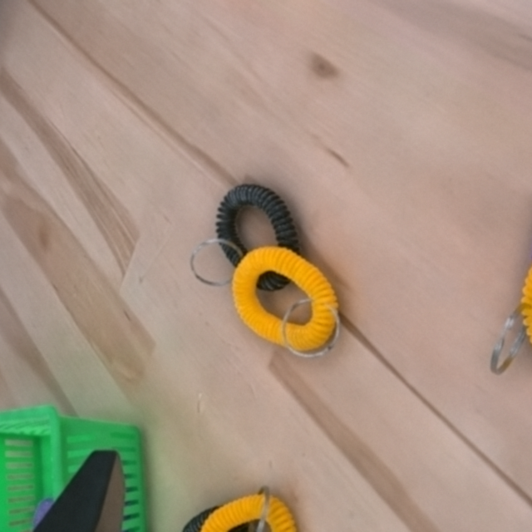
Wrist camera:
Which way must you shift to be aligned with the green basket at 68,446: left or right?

left

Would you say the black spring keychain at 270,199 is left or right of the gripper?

left

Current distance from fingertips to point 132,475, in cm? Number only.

34.9

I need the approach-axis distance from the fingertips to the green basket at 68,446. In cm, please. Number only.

18.4

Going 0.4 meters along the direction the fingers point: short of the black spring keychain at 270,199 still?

No.

